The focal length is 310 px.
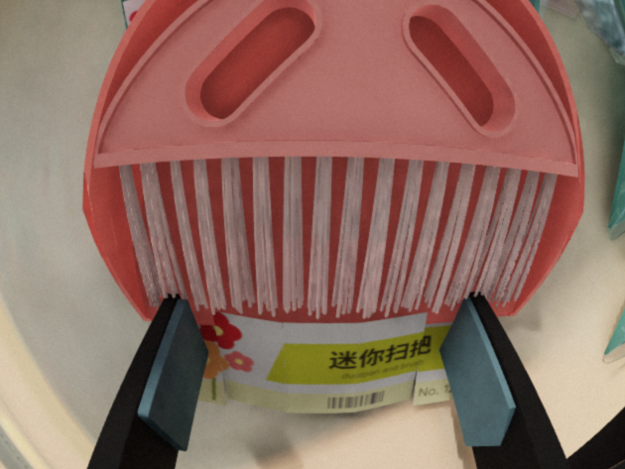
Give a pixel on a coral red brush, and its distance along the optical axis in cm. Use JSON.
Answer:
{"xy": [364, 101], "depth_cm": 5.5}

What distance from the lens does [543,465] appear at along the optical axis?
41 mm

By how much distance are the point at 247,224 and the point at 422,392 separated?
0.088m

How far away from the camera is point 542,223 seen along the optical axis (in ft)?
0.233

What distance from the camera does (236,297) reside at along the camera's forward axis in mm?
84

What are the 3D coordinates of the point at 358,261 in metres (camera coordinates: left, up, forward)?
(-0.014, -0.008, 0.091)

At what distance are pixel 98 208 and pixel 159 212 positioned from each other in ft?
0.053

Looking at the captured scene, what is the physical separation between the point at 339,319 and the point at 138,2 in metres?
0.116

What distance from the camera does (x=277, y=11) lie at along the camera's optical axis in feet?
0.212

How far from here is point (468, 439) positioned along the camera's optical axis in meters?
0.071

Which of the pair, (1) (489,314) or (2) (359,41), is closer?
(2) (359,41)

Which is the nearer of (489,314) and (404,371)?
(489,314)

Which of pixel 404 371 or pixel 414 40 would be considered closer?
pixel 414 40

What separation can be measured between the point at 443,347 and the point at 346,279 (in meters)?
0.049

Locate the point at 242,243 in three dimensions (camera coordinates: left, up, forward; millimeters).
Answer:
(17, -2, 75)

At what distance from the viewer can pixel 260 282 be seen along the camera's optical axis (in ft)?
0.267

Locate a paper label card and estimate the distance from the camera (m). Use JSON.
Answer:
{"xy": [392, 347], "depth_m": 0.098}

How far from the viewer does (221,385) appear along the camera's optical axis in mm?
102

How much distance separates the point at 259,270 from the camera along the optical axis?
79 millimetres
